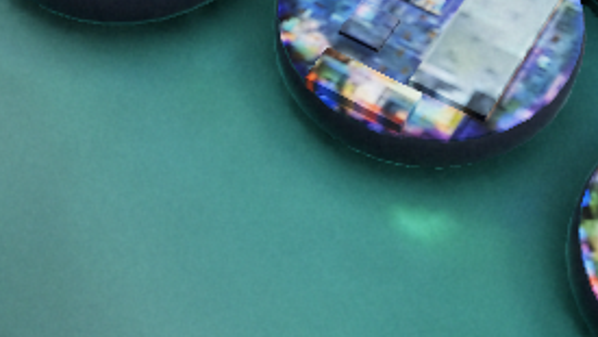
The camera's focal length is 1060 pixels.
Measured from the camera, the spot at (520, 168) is 0.152 meters away.
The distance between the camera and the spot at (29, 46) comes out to 0.159 meters.
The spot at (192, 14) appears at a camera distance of 0.164 meters.
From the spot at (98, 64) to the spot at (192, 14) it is 0.017 meters.
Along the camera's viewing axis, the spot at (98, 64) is 0.158 meters out.
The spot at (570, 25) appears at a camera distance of 0.151 meters.
